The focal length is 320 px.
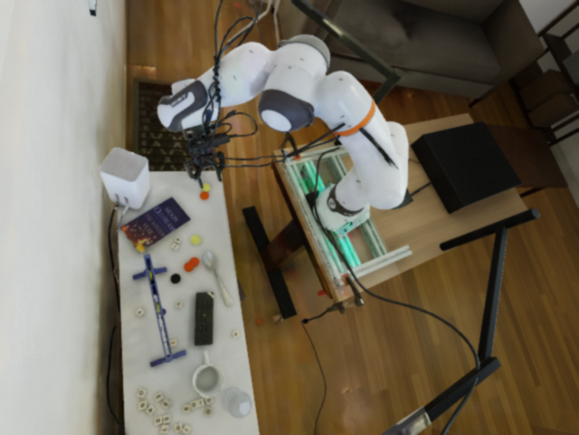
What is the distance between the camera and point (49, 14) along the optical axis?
551mm

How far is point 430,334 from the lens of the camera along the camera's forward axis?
200.8cm

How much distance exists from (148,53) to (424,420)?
7.690 feet

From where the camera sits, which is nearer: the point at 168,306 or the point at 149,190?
the point at 168,306

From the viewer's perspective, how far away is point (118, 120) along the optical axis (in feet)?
5.124

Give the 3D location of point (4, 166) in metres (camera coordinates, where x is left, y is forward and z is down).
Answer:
(0.335, 0.376, -0.060)

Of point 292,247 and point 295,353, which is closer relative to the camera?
point 292,247

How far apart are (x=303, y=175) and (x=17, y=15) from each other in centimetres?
91.2

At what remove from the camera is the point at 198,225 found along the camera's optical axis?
1.129 meters

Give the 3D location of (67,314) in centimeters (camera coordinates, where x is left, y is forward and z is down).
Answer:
(43.1, 62.1, 18.9)

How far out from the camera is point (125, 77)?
192.0 cm

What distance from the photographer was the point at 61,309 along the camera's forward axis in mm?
581

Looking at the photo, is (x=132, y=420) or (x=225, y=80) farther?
(x=132, y=420)

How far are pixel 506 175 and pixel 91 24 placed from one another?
172.6 cm

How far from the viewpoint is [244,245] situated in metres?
1.810

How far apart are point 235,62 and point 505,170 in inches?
55.37

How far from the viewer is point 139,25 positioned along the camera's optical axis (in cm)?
210.8
